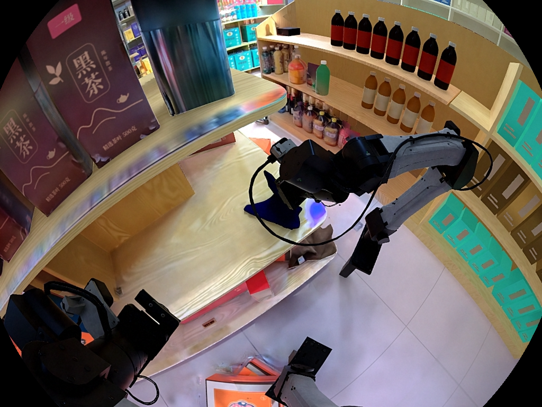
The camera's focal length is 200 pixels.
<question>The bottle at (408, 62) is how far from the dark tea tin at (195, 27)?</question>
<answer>90.7 centimetres</answer>
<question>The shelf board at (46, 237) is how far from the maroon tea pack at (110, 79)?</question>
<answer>23.8 centimetres</answer>
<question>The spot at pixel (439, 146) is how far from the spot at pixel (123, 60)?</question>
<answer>48.1 centimetres</answer>
